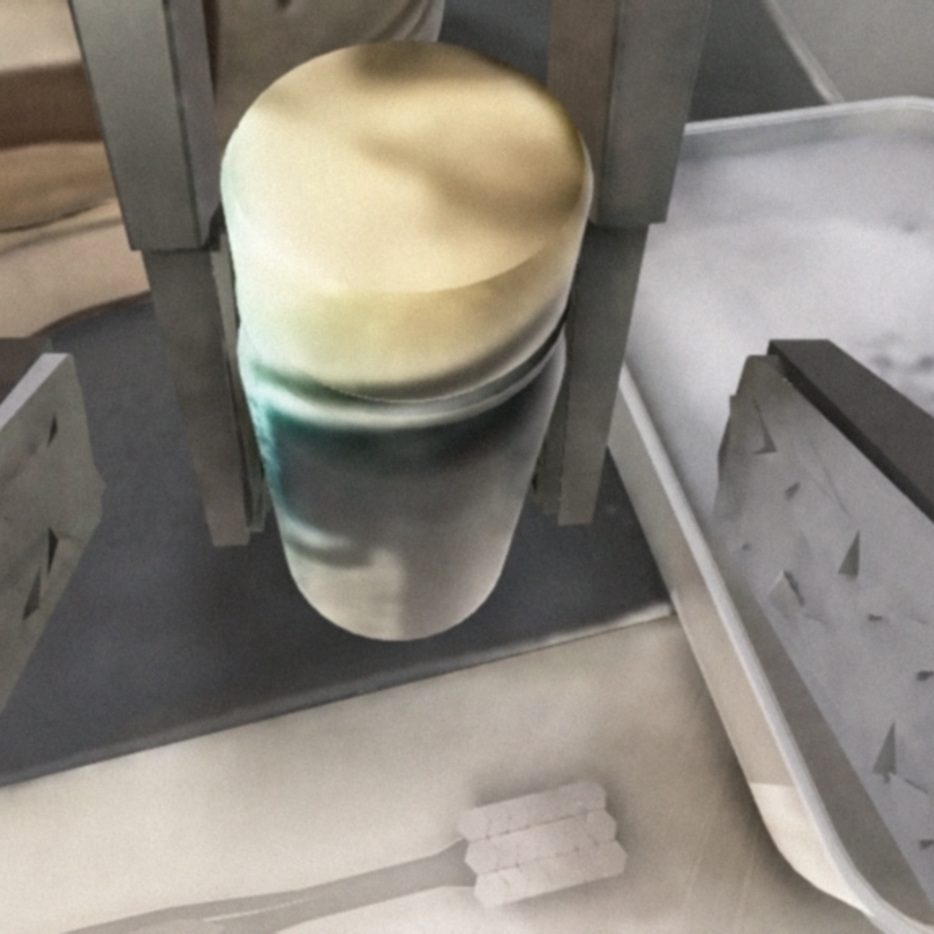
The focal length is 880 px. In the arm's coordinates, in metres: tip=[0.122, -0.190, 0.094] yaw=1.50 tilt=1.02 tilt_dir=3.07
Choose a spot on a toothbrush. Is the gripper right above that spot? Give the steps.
Toothbrush: at (514, 855)
Going straight down, the gripper lands at: (388, 745)
Error right in the picture ≈ 0.024 m
Error up in the picture ≈ -0.022 m
Picture right, in the arm's axes = (cos(yaw), sin(yaw)) = (cos(1.50), sin(1.50)) = (0.071, 0.997)
Picture up, in the arm's axes = (-sin(yaw), cos(yaw)) = (-0.997, 0.071)
Move = error right × picture right + error up × picture up = 0.024 × (0.071, 0.997) + (-0.022) × (-0.997, 0.071) = (0.024, 0.022) m
Goal = tip + move = (0.122, -0.190) + (0.024, 0.022) = (0.146, -0.168) m
Length of the move = √(0.024² + 0.022²) = 0.033 m
Lined up (within 0.02 m)? 0.033 ≥ 0.02, so no
